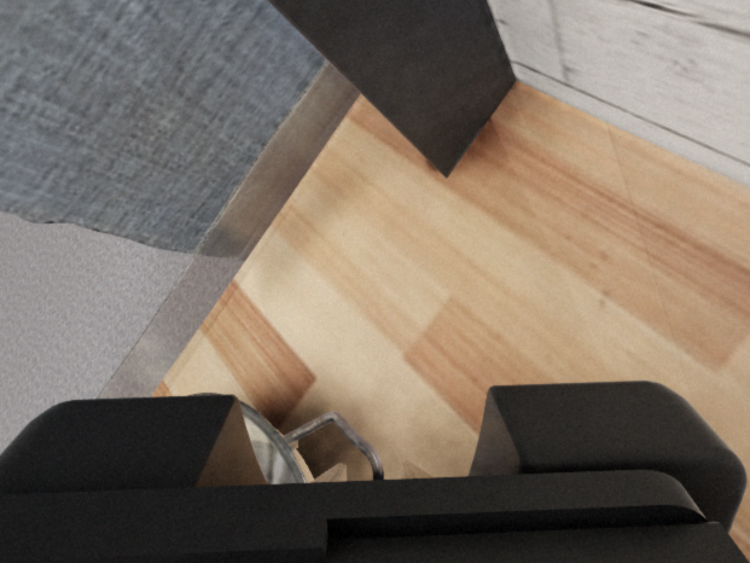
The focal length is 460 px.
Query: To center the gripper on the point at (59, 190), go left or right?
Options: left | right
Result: left
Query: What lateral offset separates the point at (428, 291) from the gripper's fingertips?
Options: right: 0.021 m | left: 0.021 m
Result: right: 0.021 m
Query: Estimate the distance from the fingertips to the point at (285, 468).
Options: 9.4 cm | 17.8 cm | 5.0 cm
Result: 5.0 cm
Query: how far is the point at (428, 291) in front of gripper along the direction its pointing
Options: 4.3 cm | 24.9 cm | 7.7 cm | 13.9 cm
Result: 4.3 cm
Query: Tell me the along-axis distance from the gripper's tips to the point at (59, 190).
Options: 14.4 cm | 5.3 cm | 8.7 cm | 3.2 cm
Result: 5.3 cm
